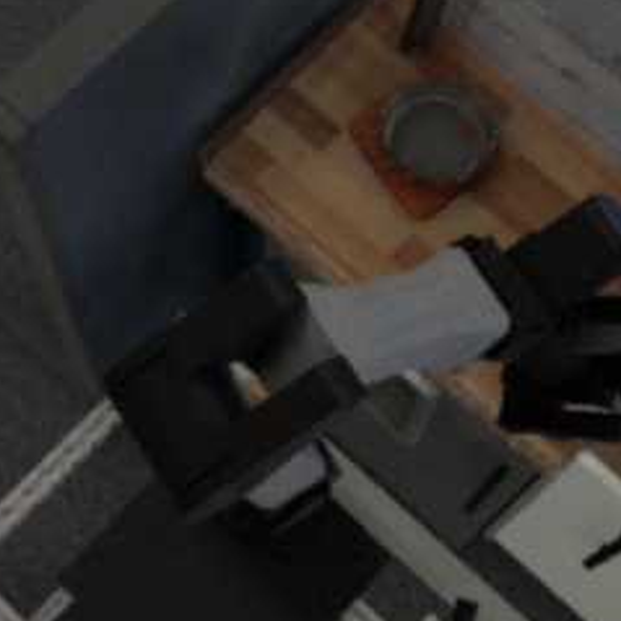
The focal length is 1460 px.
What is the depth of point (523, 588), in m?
1.75
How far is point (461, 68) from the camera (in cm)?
130.4
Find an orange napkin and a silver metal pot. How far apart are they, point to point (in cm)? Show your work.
Orange napkin: at (424, 209), depth ~ 124.8 cm
Silver metal pot: at (422, 162), depth ~ 126.5 cm
Gap in the image plane ~ 4.1 cm
Depth gap = 126.5 - 124.8 = 1.7 cm
Distance = sqrt(gap in the image plane**2 + depth gap**2) = sqrt(4.1**2 + 1.7**2) = 4.4 cm
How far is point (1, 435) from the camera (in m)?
1.80
